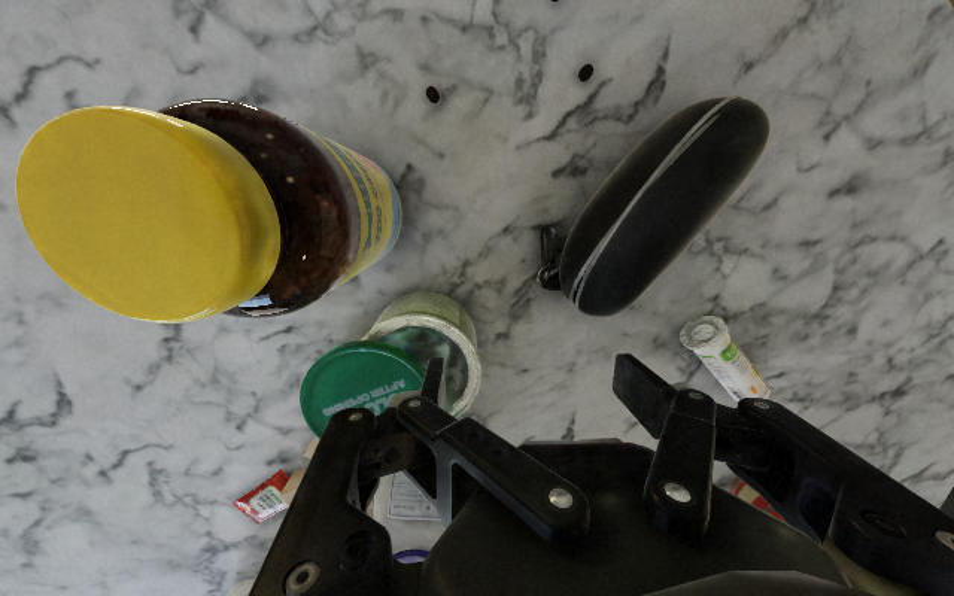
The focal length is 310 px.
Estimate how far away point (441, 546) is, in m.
0.063
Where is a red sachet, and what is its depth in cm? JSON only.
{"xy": [261, 499], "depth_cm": 29.7}
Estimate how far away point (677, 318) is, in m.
0.271
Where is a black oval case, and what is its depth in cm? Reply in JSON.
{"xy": [675, 181], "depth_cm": 16.8}
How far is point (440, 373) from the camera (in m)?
0.133
